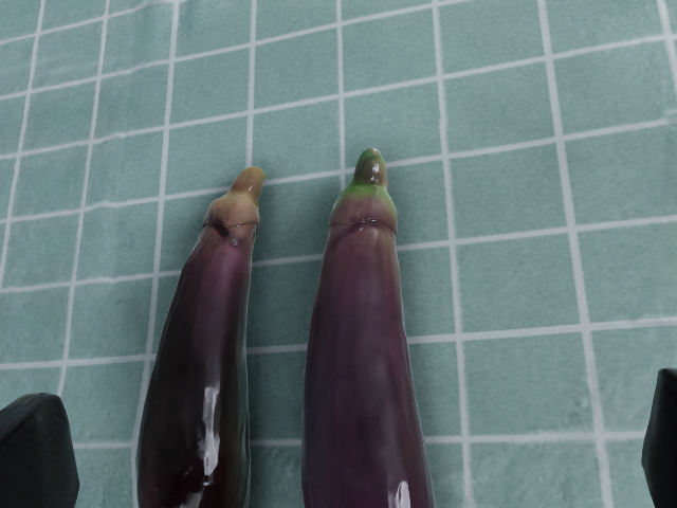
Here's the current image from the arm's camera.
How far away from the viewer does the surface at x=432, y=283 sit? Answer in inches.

10.9 in

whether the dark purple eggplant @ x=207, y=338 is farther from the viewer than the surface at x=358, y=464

yes

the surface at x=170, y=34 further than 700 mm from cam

no

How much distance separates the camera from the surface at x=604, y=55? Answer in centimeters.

28.0 cm

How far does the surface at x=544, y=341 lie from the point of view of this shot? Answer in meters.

0.255 m

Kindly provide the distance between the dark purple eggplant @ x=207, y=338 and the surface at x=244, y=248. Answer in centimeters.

4.4 cm

